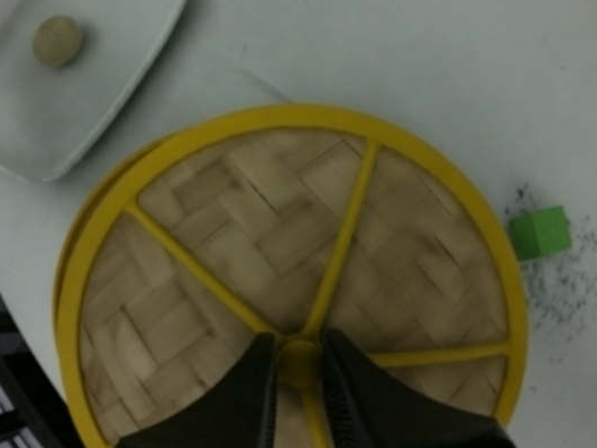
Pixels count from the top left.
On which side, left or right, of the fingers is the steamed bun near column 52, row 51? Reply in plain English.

Left, as far as I can tell.

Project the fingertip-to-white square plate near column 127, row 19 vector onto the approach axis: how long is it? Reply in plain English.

About 22.8 centimeters.

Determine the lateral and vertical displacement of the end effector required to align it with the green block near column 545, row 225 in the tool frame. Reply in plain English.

Move 18.1 centimeters to the right and 1.3 centimeters up to align with the green block near column 545, row 225.

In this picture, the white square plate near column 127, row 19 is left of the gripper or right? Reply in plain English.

Hmm, left.

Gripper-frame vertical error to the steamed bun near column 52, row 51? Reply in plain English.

Roughly 15.2 centimeters up.

